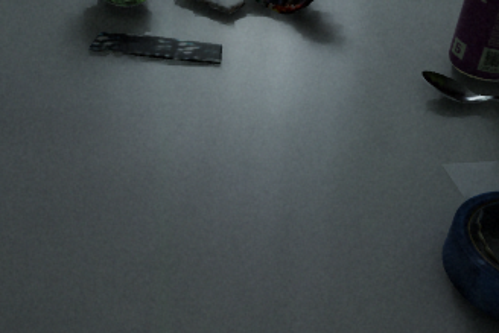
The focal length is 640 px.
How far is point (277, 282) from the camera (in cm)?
35.8
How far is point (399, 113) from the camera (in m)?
0.518
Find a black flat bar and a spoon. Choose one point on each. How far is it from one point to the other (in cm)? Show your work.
Black flat bar: at (110, 46), depth: about 53.8 cm
Spoon: at (460, 93), depth: about 55.1 cm
Gap across the image: about 30.2 cm
Depth gap = 55.1 - 53.8 = 1.3 cm
Distance = sqrt(gap across the image^2 + depth gap^2) = sqrt(30.2^2 + 1.3^2) = 30.2 cm
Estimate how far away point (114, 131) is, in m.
0.450
